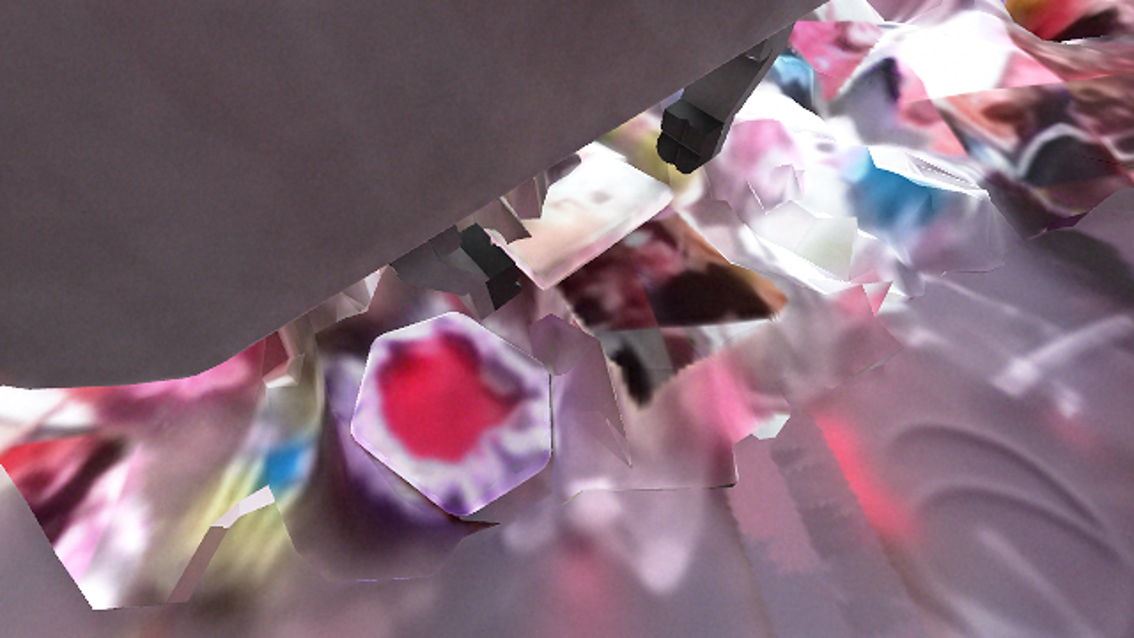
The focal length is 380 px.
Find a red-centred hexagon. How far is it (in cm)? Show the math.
Position in the image: (450, 419)
Opposite edges: (372, 342), (538, 471)
Apparent size = sqrt((538 - 372)^2 + (471 - 342)^2) = 210 px
Real size: about 6.1 cm
Distance from the camera = focal length * real size / apparent size = 380 * 6.1 / 210 = 11.0 cm
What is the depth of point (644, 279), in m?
0.13
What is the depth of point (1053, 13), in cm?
21.4
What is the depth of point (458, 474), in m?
0.10
